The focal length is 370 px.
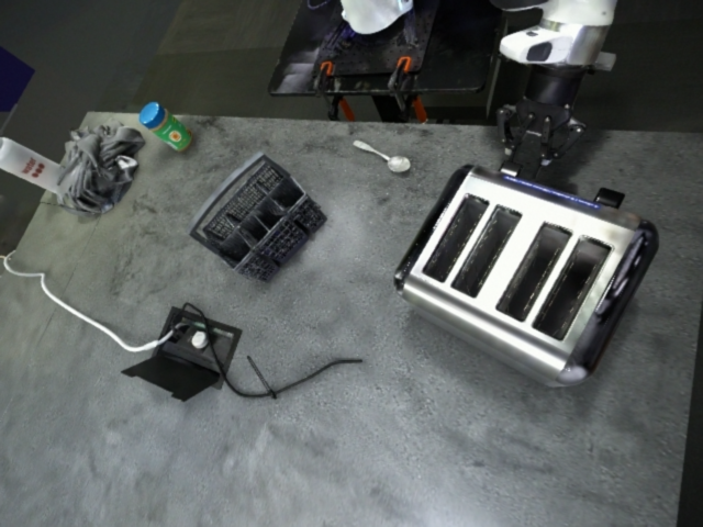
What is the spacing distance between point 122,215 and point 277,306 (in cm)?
64.7

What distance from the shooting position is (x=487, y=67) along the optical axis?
824 mm

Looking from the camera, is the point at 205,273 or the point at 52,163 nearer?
the point at 205,273

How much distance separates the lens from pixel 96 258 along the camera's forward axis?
1.10 metres

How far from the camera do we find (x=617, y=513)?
522mm

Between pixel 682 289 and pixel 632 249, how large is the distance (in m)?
0.22

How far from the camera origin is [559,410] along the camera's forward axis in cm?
58.3

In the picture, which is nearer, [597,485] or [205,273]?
[597,485]

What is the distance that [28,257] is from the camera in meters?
1.23

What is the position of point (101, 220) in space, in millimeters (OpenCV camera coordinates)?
(-772, -134, 1148)

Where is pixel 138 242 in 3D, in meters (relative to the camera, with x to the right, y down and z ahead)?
(-0.604, -0.061, 1.055)

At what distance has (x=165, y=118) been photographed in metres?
1.02

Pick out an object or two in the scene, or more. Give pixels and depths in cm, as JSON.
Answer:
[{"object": "black outlet lid", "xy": [171, 371], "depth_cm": 83.7}, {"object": "gray cloth", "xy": [97, 176], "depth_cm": 113.2}, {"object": "dark gray basket", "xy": [260, 225], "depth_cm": 82.2}, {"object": "black power cord", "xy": [178, 332], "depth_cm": 90.4}, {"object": "silver spoon", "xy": [398, 164], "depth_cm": 82.8}]

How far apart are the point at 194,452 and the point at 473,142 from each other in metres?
0.88

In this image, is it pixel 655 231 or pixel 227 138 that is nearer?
pixel 655 231

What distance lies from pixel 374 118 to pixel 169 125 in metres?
1.34

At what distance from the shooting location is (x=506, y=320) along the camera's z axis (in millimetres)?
477

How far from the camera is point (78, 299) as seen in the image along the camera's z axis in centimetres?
107.1
